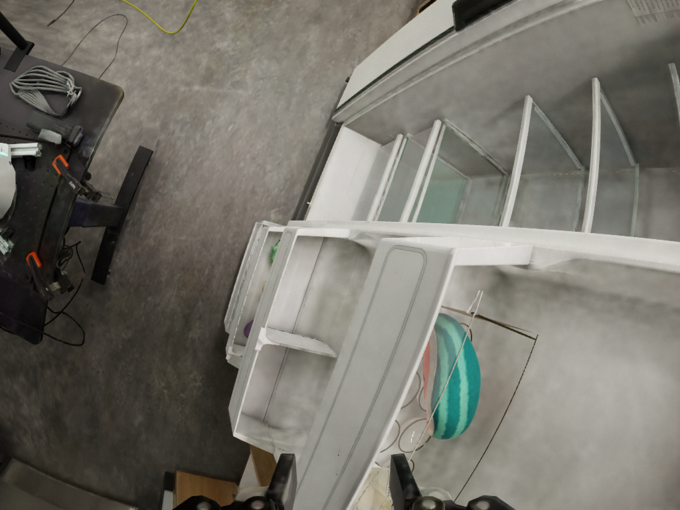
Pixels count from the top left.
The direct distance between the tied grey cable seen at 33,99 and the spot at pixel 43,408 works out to 161.6 cm.
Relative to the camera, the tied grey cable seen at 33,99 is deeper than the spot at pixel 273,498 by 29.1 cm.
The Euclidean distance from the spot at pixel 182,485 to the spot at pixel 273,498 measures 174.4 cm.
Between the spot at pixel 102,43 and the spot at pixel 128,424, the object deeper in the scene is the spot at pixel 128,424.
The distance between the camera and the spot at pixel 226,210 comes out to 132.1 cm.
